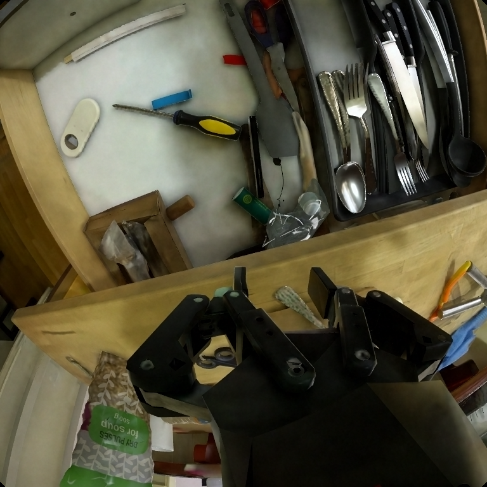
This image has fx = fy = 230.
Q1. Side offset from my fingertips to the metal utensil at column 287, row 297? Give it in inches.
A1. right 0.9

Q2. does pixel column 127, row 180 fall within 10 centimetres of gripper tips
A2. nope

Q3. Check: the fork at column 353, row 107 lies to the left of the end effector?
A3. nope

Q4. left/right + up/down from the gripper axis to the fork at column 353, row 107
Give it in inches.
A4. right 5.9 / up 7.3

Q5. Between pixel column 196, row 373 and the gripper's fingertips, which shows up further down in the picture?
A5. pixel column 196, row 373

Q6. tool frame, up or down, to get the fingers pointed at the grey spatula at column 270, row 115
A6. up

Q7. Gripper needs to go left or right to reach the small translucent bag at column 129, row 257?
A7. left

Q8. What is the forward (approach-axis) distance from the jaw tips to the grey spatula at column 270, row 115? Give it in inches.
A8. 7.3

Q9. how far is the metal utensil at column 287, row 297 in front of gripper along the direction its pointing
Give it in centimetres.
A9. 4.7

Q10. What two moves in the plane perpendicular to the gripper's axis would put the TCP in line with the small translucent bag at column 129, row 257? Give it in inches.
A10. left 8.1 / down 2.1

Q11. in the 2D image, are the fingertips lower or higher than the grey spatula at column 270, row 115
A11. lower

